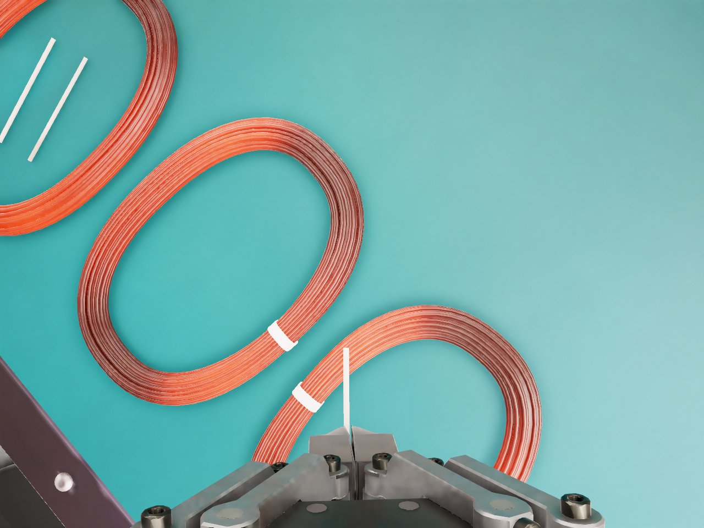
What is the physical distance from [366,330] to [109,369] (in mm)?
121

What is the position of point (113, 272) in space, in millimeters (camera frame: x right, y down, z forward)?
(-113, 4, 288)

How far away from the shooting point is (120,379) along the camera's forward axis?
281 mm

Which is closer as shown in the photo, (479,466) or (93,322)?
(479,466)

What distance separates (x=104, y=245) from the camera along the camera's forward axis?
0.931 feet

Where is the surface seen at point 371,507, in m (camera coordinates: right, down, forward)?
(0.004, 0.053, 0.132)

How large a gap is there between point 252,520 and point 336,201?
17.7 centimetres

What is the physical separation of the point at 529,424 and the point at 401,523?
149 mm

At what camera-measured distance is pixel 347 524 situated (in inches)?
4.86

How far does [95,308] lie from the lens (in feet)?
0.94

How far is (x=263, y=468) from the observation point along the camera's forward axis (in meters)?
0.14

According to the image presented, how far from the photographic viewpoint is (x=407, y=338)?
26.5 centimetres

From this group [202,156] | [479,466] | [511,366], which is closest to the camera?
[479,466]

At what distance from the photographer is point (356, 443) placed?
7.14 inches

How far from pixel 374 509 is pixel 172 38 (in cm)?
23.9

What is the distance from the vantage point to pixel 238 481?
0.427 feet

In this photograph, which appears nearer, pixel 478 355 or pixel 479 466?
pixel 479 466
